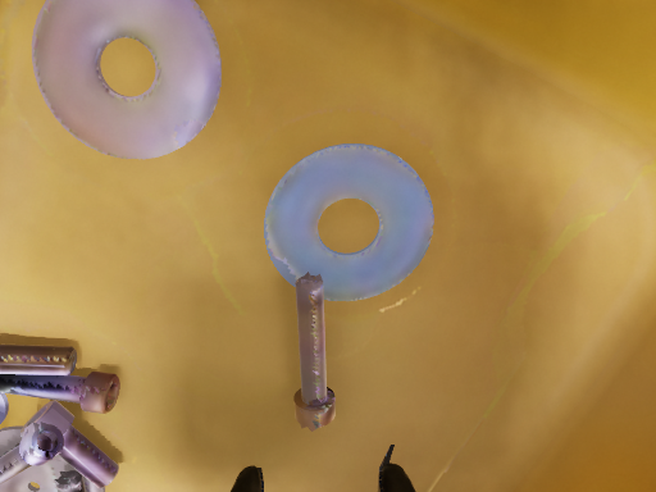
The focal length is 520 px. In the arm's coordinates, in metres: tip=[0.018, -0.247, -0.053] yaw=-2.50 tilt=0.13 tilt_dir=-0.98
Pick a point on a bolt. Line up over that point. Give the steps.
Bolt: pixel (310, 326)
Spot straight below the gripper: (323, 405)
Offset right in the picture ~ -0.004 m
Offset up in the picture ~ 0.025 m
Picture right, in the arm's axes = (cos(yaw), sin(yaw)) = (cos(-2.50), sin(-2.50)) = (-0.801, -0.598)
Picture up, in the arm's axes = (-sin(yaw), cos(yaw)) = (0.598, -0.801)
Move = offset right * picture right + offset up * picture up = -0.004 * (-0.801, -0.598) + 0.025 * (0.598, -0.801) = (0.018, -0.018) m
New position = tip + move = (0.018, -0.247) + (0.018, -0.018) = (0.036, -0.265) m
Length of the move = sqrt(0.018**2 + (-0.018)**2) = 0.025 m
Lined up before moving (within 0.02 m)? 0.025 >= 0.02, so no
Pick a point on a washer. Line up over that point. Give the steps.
Washer: pixel (135, 128)
Spot straight below the gripper: (323, 405)
Offset right in the picture ~ -0.037 m
Offset up in the picture ~ 0.063 m
Picture right, in the arm's axes = (cos(yaw), sin(yaw)) = (cos(-2.50), sin(-2.50)) = (-0.801, -0.598)
Picture up, in the arm's axes = (-sin(yaw), cos(yaw)) = (0.598, -0.801)
Move = offset right * picture right + offset up * picture up = -0.037 * (-0.801, -0.598) + 0.063 * (0.598, -0.801) = (0.067, -0.028) m
New position = tip + move = (0.018, -0.247) + (0.067, -0.028) = (0.085, -0.275) m
Length of the move = sqrt(0.067**2 + (-0.028)**2) = 0.073 m
Lined up before moving (within 0.02 m)? 0.073 >= 0.02, so no
